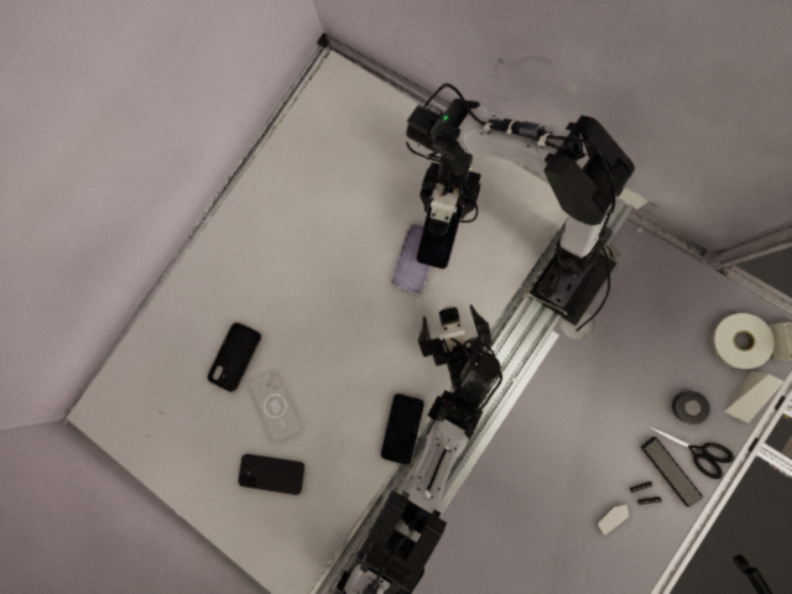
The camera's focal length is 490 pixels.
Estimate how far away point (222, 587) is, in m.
1.014
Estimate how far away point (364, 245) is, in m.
1.141
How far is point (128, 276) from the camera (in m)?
1.104
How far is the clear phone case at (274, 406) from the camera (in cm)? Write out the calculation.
Physical size ~ 15.2 cm
Edges: (261, 375), (287, 436)
Size in the image = sqrt((287 - 261)**2 + (436 - 375)**2) = 66 px
Depth = focal length * physical size / size in the image = 490 * 15.2 / 66 = 112.8 cm
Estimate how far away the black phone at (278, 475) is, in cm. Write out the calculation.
Physical size ~ 14.7 cm
Edges: (240, 469), (303, 479)
Size in the image = sqrt((303 - 240)**2 + (479 - 469)**2) = 64 px
Depth = focal length * physical size / size in the image = 490 * 14.7 / 64 = 112.5 cm
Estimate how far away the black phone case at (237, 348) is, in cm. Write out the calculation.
Physical size ~ 15.5 cm
Edges: (219, 387), (248, 326)
Size in the image = sqrt((248 - 219)**2 + (387 - 326)**2) = 68 px
Depth = focal length * physical size / size in the image = 490 * 15.5 / 68 = 111.7 cm
